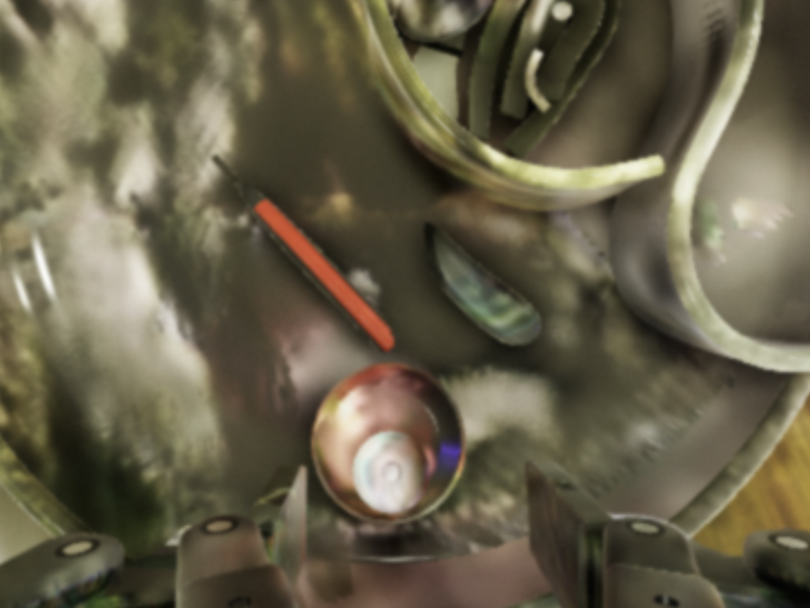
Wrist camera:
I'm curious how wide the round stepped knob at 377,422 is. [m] 0.046 metres
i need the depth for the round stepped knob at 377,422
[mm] 160 millimetres
